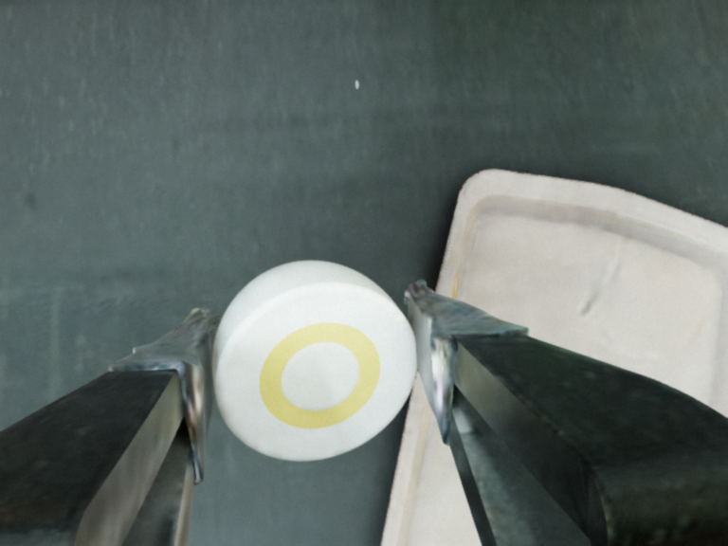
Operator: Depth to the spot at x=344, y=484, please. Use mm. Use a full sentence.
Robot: The spot at x=344, y=484 lies at roughly 336 millimeters from the camera.
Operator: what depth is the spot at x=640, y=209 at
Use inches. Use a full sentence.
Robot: The range from the camera to the spot at x=640, y=209 is 14 inches.
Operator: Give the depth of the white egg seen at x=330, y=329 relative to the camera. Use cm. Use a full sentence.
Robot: The range from the camera to the white egg seen at x=330, y=329 is 14 centimeters.
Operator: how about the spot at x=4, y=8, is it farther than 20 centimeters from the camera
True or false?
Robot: true
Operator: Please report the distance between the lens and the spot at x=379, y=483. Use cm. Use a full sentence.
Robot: The estimated depth of the spot at x=379, y=483 from the camera is 34 centimeters.
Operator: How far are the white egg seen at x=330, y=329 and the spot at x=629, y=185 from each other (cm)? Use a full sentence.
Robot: The spot at x=629, y=185 lies at a distance from the white egg seen at x=330, y=329 of about 28 centimeters.
